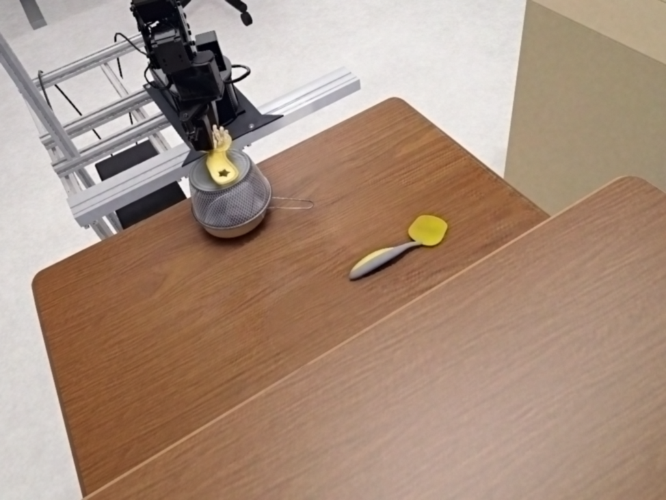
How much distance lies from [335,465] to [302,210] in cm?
41.0

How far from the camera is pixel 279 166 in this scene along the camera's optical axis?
80.3cm

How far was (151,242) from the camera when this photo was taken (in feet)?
2.437

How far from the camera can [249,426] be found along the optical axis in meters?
0.416

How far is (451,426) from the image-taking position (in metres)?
0.393

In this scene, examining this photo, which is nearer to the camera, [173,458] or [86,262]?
[173,458]

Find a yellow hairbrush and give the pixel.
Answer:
[221,162]

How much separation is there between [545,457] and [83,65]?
1024mm

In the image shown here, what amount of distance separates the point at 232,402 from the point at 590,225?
0.395 metres

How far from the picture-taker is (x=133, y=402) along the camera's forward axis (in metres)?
0.593

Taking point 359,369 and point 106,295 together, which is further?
point 106,295

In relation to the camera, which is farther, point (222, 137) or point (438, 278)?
point (222, 137)

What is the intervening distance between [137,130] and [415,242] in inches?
19.39

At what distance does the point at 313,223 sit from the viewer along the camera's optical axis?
0.720m

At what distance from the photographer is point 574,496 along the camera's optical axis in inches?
13.89

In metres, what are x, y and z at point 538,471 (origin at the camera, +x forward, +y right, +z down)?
(0.366, 0.138, 0.149)

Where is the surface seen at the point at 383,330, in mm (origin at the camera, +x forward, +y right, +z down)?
(451, 42, 67)

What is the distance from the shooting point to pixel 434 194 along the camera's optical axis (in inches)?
28.36
